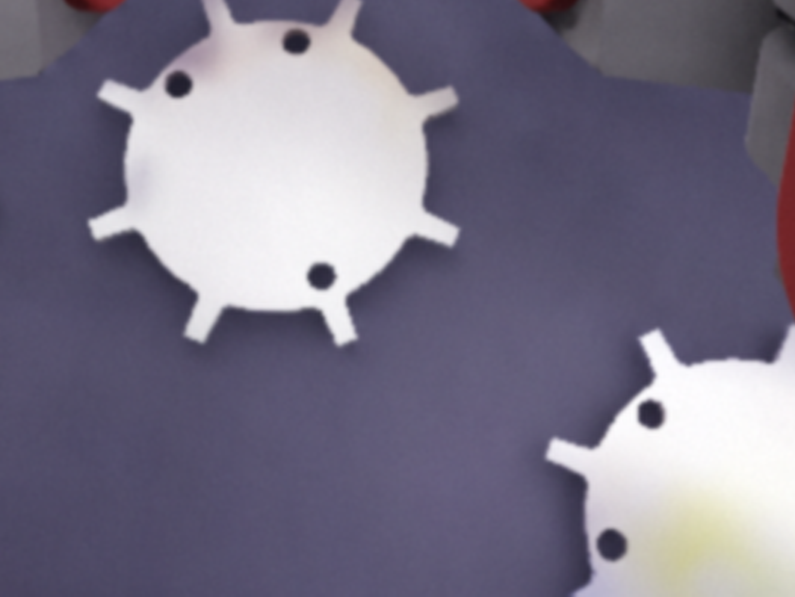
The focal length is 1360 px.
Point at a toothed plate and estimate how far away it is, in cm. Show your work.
Location: (338, 199)
Opposite edges: (127, 166), (425, 173)
Size in the image = √((425 − 127)² + (173 − 166)²) = 298 px
True size ≈ 3.4 cm
Depth = focal length × true size / size in the image = 1360 × 3.4 / 298 = 15.5 cm
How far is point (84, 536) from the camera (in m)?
0.148
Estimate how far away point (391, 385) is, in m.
0.152
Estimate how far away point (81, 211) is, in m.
0.157
